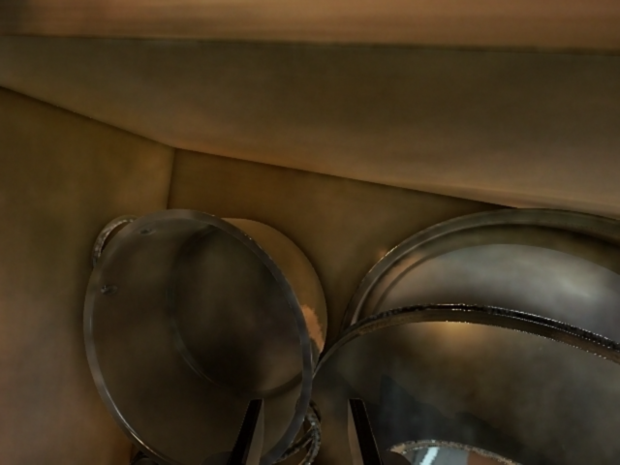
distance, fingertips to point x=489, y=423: 10.5 cm.
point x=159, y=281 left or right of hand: Left.
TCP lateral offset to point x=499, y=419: 10.8 cm right.
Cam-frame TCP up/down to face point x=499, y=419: Down.
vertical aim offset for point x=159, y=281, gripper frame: 2.9 cm up.
